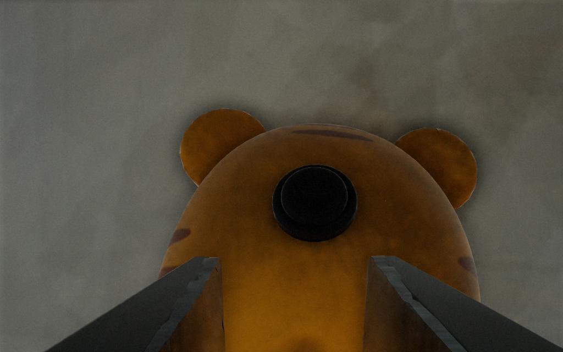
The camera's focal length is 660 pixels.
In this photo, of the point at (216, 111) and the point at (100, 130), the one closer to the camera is the point at (216, 111).
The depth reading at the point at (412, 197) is 10 cm.
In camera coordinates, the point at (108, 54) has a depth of 15 cm.
